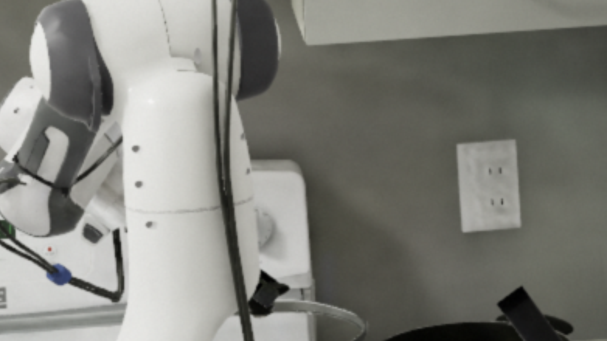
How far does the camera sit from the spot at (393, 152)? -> The depth is 3.03 m.
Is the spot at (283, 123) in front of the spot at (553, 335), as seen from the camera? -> Nope.
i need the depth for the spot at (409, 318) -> The depth is 3.08 m.
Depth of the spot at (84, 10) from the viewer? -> Estimated at 2.07 m.
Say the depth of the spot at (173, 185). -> Maybe 2.01 m.
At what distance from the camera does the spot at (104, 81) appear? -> Estimated at 2.05 m.
